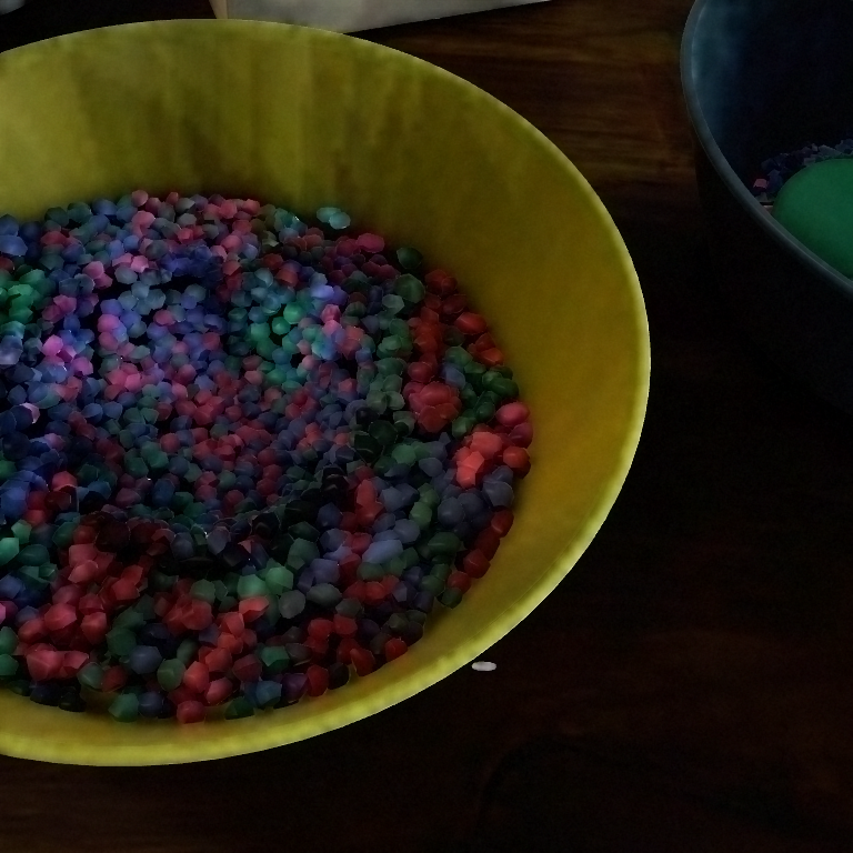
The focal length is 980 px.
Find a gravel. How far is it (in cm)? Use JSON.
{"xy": [88, 410], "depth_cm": 21.7}
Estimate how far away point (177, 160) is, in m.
0.250
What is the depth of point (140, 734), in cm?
15.4
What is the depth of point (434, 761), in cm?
20.9
